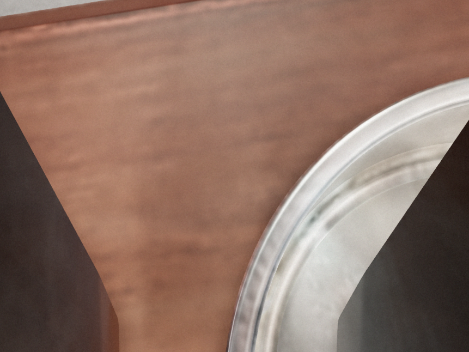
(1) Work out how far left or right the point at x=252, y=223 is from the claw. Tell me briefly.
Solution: About 5 millimeters to the right, I think.
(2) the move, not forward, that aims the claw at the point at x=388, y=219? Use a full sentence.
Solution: Move the gripper 32 millimeters to the right and 15 millimeters up.
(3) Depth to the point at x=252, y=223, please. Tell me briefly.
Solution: Estimated at 115 millimeters.
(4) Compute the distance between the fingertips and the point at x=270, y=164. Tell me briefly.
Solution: Estimated at 39 millimeters.
